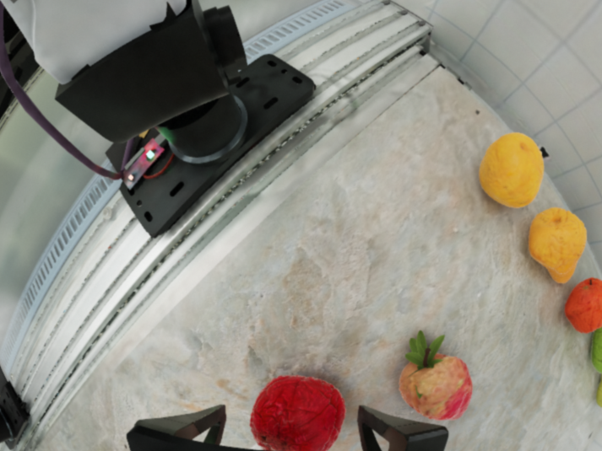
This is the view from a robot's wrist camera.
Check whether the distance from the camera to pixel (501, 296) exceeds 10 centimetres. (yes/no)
yes
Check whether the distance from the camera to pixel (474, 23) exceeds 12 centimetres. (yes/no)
yes
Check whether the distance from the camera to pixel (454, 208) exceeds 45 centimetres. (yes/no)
no
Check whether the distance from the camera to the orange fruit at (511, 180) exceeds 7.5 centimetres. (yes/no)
yes
